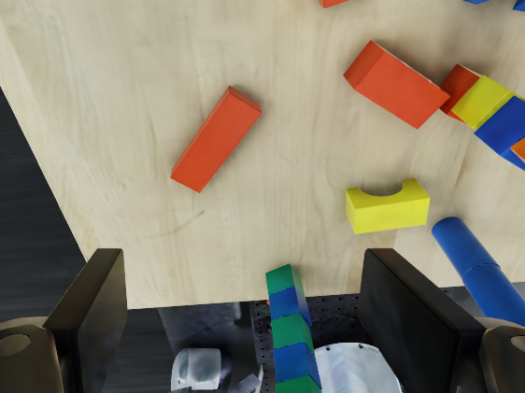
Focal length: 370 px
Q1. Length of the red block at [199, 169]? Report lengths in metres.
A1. The longest measurement of the red block at [199, 169] is around 0.091 m.

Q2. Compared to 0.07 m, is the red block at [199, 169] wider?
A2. no

